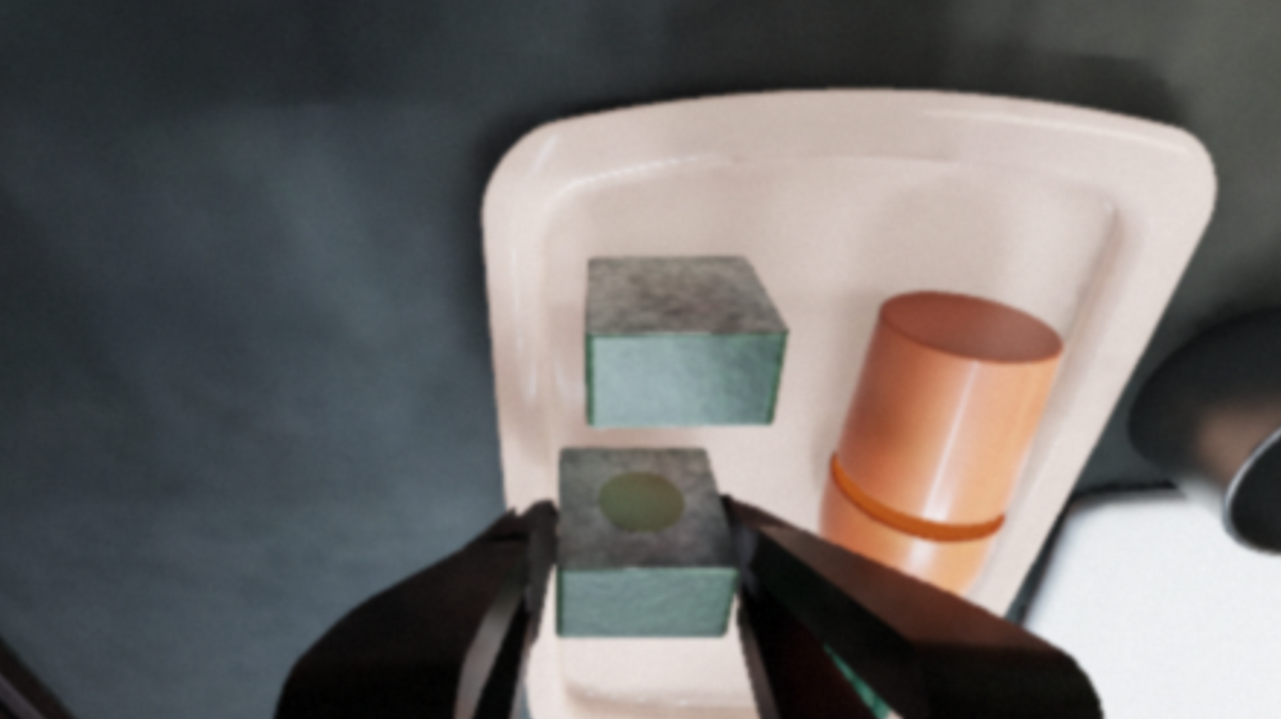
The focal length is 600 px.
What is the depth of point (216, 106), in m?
0.123
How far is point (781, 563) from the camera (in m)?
0.103
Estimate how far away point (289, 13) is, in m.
0.115
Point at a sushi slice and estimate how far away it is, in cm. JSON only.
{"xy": [636, 537], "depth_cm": 12.3}
